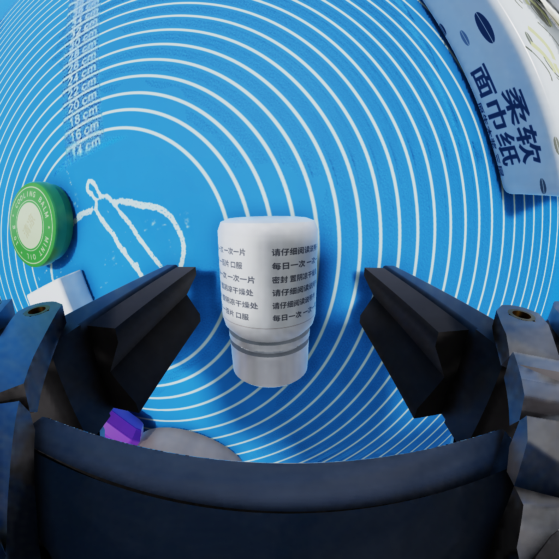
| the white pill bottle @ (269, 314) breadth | 3.3 cm |
